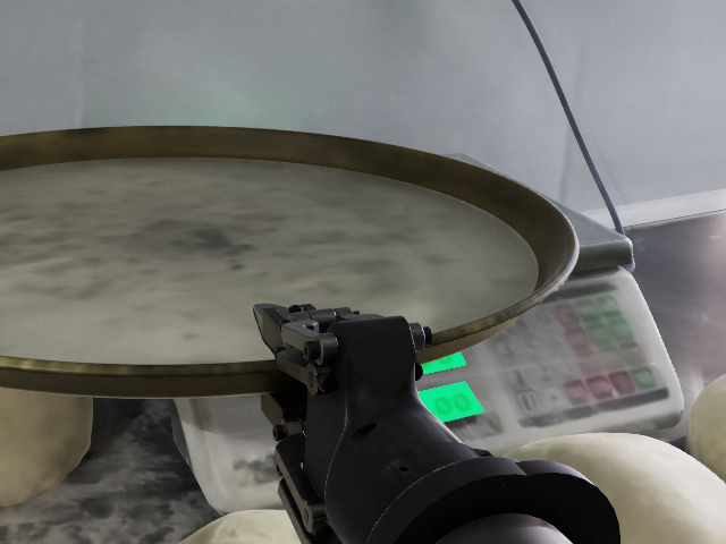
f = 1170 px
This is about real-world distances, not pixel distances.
The Euclidean distance from pixel (264, 81) to pixel (582, 411) measures 40 centimeters.
In this image, the depth of pixel (360, 277) is roughly 58 centimeters.
The range from the camera to pixel (264, 81) is 97 centimeters.
As for pixel (484, 129) and pixel (582, 411), the farther away is pixel (484, 129).
Measured from the camera, the farther of pixel (636, 130) and pixel (455, 24) is pixel (636, 130).
The distance from pixel (697, 260) to pixel (636, 130) is 18 centimeters.
